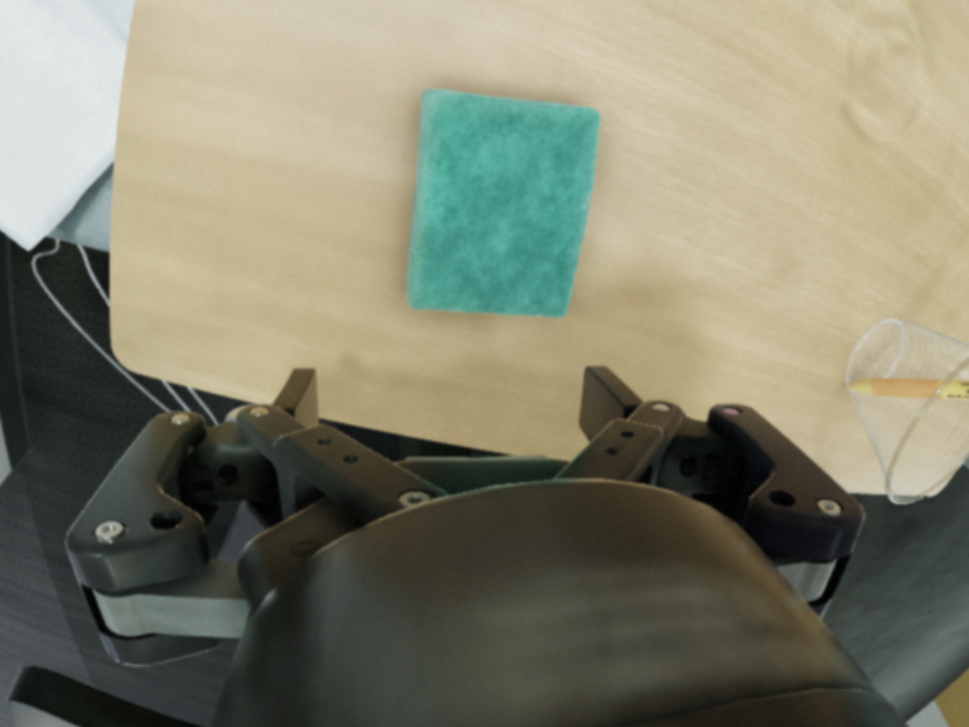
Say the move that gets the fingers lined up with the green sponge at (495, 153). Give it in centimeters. 1.5 cm right and 7.9 cm up.
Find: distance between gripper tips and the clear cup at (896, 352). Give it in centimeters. 23.3 cm.
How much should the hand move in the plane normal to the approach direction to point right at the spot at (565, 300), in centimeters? 4.5 cm right and 2.6 cm up.
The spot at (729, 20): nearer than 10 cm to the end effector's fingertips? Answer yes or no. No.
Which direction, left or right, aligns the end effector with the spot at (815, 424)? Right.
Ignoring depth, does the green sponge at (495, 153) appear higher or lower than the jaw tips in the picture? Higher.
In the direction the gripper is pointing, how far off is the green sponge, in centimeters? 0.5 cm.
